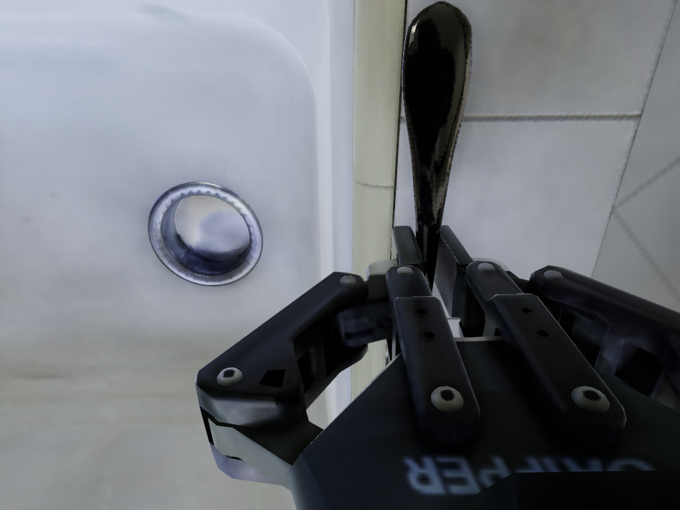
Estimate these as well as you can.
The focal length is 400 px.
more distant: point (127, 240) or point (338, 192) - Point (127, 240).
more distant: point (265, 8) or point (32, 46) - Point (32, 46).
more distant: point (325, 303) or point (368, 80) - Point (368, 80).
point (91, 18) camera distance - 28.0 cm.
